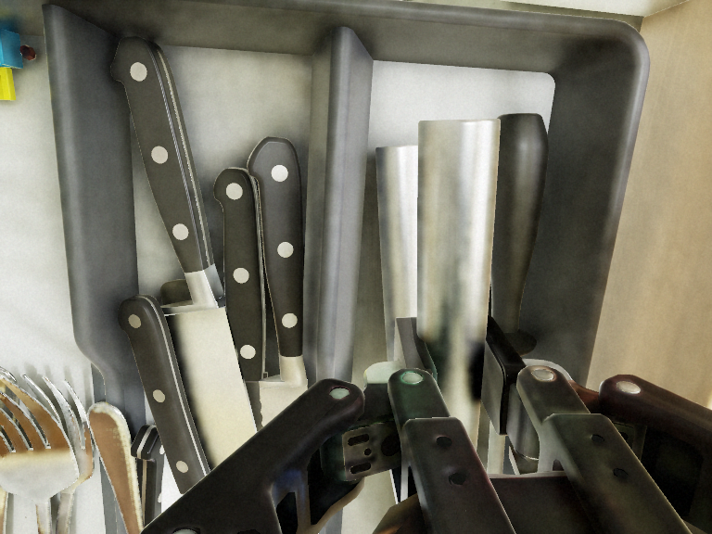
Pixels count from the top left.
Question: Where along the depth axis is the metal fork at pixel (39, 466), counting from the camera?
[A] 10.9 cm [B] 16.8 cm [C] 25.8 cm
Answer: C

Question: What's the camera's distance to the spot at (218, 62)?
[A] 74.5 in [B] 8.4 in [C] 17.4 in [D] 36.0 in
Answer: B

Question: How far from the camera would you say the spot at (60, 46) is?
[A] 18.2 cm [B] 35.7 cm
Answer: A

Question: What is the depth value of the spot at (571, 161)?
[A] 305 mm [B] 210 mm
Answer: B

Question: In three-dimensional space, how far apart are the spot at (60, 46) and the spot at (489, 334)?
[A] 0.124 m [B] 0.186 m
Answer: B

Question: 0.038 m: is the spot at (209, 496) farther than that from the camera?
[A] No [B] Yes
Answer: B

